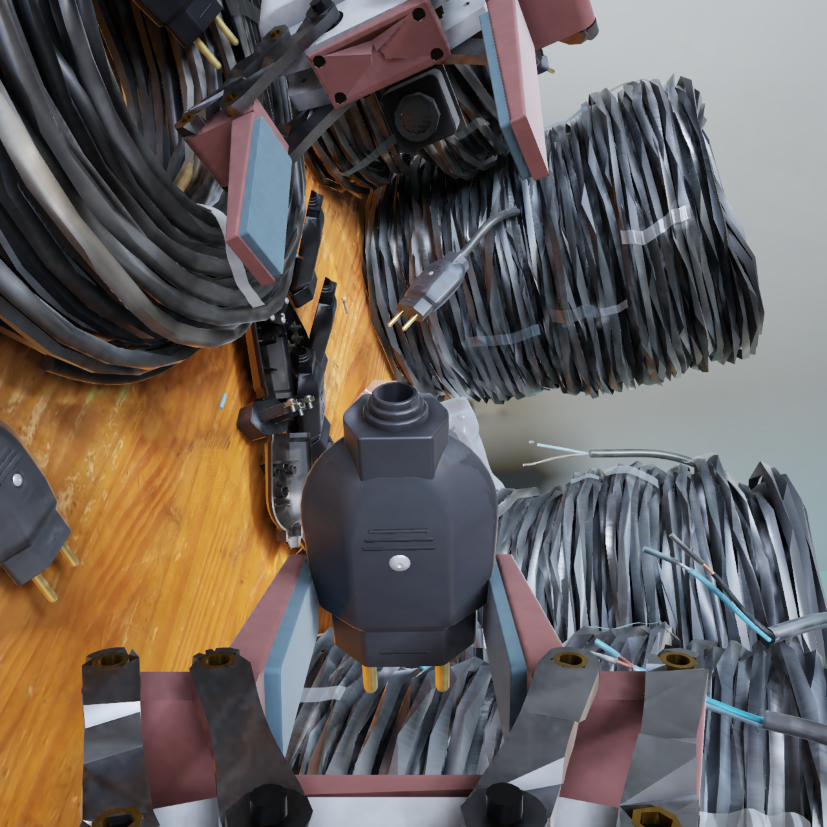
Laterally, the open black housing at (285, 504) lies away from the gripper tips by 8.0 centimetres left.
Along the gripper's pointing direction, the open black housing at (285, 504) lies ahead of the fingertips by 32.0 centimetres.
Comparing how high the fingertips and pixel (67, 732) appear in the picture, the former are higher.
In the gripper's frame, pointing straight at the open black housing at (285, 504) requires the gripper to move down.
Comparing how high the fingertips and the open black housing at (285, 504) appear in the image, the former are lower.
